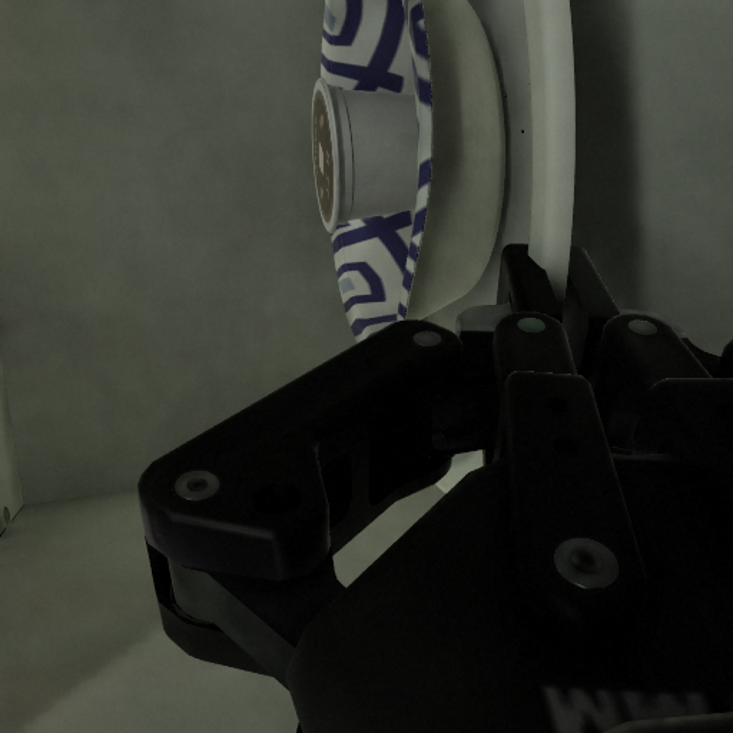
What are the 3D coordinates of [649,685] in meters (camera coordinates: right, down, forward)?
(0.027, 0.030, 0.068)

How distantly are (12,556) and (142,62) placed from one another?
0.27 m

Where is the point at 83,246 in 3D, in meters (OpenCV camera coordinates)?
(-0.162, -0.068, 0.412)

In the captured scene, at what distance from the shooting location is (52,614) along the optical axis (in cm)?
26.7

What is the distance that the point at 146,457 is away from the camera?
0.43m

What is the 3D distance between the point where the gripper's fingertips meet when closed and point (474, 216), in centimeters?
4.5

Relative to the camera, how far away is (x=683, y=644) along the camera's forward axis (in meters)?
0.07

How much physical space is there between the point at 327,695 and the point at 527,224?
160 mm

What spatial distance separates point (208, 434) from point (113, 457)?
1.177 ft

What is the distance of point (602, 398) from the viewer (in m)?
0.13

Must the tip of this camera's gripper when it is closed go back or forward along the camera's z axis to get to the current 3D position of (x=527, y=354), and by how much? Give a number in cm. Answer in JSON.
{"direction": "back", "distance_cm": 5.3}

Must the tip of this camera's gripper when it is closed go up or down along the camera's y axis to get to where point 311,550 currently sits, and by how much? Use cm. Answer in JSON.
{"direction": "down", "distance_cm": 4.0}

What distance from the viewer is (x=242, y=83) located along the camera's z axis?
0.42 meters

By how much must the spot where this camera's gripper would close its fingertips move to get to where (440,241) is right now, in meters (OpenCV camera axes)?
(-0.018, -0.016, 0.034)

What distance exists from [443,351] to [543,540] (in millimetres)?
46

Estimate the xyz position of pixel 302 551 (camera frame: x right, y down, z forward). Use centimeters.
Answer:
(-0.7, 2.1, 8.4)

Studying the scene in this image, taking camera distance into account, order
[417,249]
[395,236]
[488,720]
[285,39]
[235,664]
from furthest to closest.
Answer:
[285,39]
[395,236]
[417,249]
[235,664]
[488,720]

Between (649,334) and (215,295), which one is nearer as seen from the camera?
(649,334)

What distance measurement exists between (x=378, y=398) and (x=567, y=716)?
2.07 inches

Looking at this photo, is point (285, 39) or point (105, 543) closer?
point (105, 543)

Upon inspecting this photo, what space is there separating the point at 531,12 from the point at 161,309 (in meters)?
0.33

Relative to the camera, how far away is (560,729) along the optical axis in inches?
2.53

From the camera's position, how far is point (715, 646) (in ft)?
0.24

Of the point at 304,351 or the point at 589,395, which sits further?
the point at 304,351

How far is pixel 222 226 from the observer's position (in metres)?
0.43

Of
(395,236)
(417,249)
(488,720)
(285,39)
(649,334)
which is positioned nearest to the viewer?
(488,720)

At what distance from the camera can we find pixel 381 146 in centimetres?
22.6
